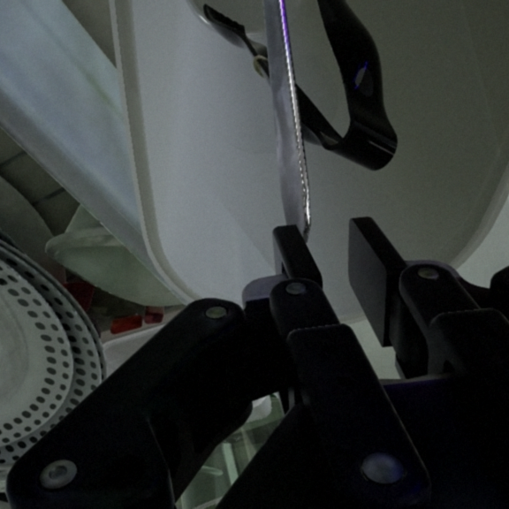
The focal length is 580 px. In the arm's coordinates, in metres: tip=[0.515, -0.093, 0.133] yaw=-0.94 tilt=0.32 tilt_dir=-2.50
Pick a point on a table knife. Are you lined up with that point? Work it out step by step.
Table knife: at (292, 132)
Going straight down, the gripper lands at: (300, 168)
Offset right in the image ≈ -0.002 m
Offset up in the image ≈ 0.008 m
Image right, in the arm's axes = (cos(yaw), sin(yaw)) = (cos(-0.94), sin(-0.94)) = (0.590, -0.808)
Image up, in the arm's axes = (-sin(yaw), cos(yaw)) = (0.808, 0.590)
Move = offset right × image right + offset up × image up = -0.002 × (0.590, -0.808) + 0.008 × (0.808, 0.590) = (0.005, 0.006) m
New position = tip + move = (0.515, -0.093) + (0.005, 0.006) = (0.520, -0.087) m
Distance to move = √(0.005² + 0.006²) = 0.008 m
Lined up (within 0.02 m)? 0.008 < 0.02, so yes
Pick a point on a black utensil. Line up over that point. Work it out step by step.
Black utensil: at (347, 44)
Going straight down, the gripper lands at: (300, 168)
Offset right in the image ≈ 0.021 m
Offset up in the image ≈ 0.029 m
Image right, in the arm's axes = (cos(yaw), sin(yaw)) = (cos(-0.94), sin(-0.94)) = (0.590, -0.808)
Image up, in the arm's axes = (-sin(yaw), cos(yaw)) = (0.808, 0.590)
Move = offset right × image right + offset up × image up = 0.021 × (0.590, -0.808) + 0.029 × (0.808, 0.590) = (0.036, 0.000) m
New position = tip + move = (0.515, -0.093) + (0.036, 0.000) = (0.551, -0.093) m
Distance to move = √(0.036² + 0.000²) = 0.036 m
Lined up to begin with (within 0.02 m)? 0.036 ≥ 0.02, so no
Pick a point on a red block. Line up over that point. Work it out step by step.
Red block: at (128, 322)
Going straight down, the gripper lands at: (300, 168)
Offset right in the image ≈ -0.110 m
Offset up in the image ≈ -0.243 m
Image right, in the arm's axes = (cos(yaw), sin(yaw)) = (cos(-0.94), sin(-0.94)) = (0.590, -0.808)
Image up, in the arm's axes = (-sin(yaw), cos(yaw)) = (0.808, 0.590)
Move = offset right × image right + offset up × image up = -0.110 × (0.590, -0.808) + (-0.243) × (0.808, 0.590) = (-0.261, -0.054) m
New position = tip + move = (0.515, -0.093) + (-0.261, -0.054) = (0.254, -0.147) m
Distance to move = √((-0.261)² + (-0.054)²) = 0.267 m
Lined up to begin with (within 0.02 m)? 0.267 ≥ 0.02, so no
